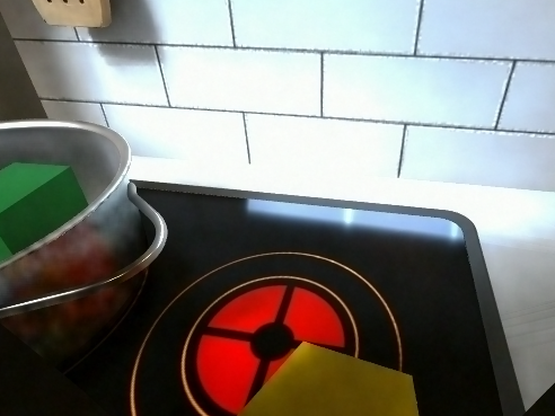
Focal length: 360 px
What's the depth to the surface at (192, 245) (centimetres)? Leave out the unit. 17.8
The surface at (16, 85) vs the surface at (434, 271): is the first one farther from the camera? Yes
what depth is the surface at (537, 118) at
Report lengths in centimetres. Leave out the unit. 16.8
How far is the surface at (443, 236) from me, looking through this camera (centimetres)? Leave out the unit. 16.3
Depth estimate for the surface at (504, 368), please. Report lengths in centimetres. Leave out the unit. 10.9
